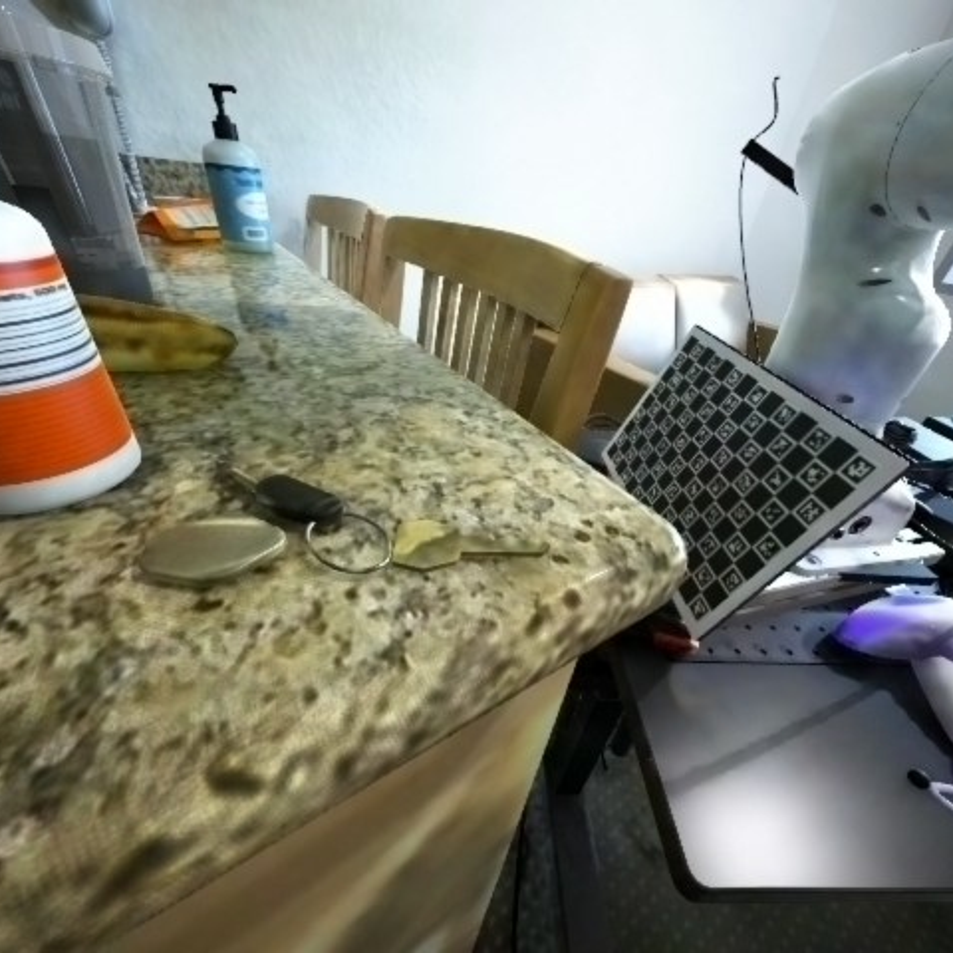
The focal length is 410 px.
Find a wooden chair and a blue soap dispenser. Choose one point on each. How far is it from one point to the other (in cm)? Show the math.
Wooden chair: at (574, 294), depth: about 32.3 cm
Blue soap dispenser: at (235, 219), depth: about 56.8 cm
Difference in the image plane: about 46.9 cm
Depth difference = 56.8 - 32.3 = 24.5 cm
Straight-line distance = sqrt(difference in the image plane^2 + depth difference^2) = sqrt(46.9^2 + 24.5^2) = 52.9 cm
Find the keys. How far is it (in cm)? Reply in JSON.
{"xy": [276, 497], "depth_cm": 14.5}
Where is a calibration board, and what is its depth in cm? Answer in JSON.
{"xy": [773, 493], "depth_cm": 33.3}
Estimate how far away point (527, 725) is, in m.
0.240
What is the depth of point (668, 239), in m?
1.699
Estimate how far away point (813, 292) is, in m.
0.339
